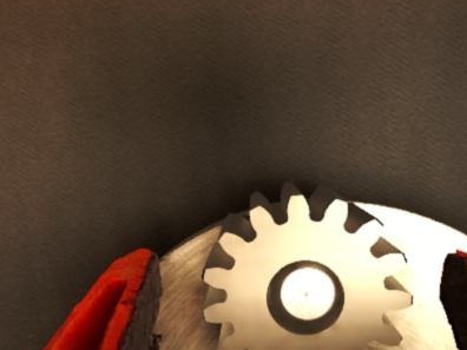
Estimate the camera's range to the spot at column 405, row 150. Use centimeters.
Its depth is about 12.2 centimeters.
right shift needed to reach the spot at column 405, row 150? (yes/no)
yes
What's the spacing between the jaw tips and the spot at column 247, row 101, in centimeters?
Roughly 4.8 centimeters.
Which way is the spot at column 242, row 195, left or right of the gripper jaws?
From what I can see, left.
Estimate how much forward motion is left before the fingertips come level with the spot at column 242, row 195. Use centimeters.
3.1 centimeters.
